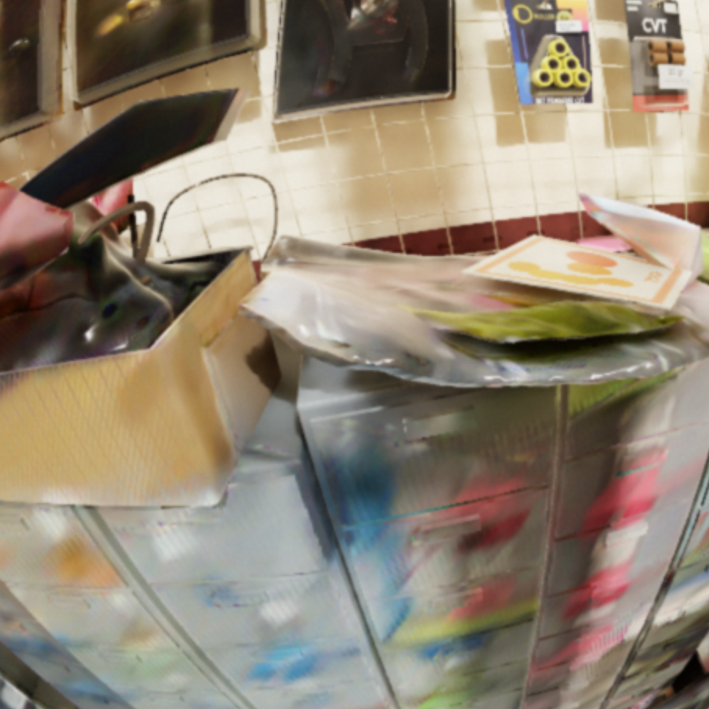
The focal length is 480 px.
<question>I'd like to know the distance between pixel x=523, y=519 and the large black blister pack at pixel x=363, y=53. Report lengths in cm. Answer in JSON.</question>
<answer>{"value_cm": 41.7}</answer>
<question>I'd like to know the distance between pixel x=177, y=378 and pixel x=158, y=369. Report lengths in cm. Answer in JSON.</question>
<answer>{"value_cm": 1.7}</answer>
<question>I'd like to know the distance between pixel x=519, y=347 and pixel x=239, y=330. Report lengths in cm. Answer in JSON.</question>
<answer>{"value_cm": 19.2}</answer>
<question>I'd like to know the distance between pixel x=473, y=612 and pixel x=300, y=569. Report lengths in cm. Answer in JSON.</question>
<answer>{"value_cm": 17.7}</answer>
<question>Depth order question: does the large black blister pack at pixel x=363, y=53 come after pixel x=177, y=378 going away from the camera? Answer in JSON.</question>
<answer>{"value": true}</answer>
